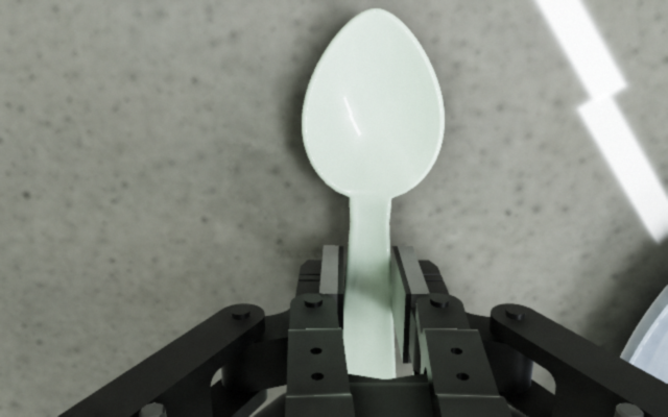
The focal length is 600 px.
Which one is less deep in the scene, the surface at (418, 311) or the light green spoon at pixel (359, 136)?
The surface at (418, 311).
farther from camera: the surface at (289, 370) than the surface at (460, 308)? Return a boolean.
False
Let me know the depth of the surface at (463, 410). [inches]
4.1 inches.
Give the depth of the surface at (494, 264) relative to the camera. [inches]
8.7 inches.
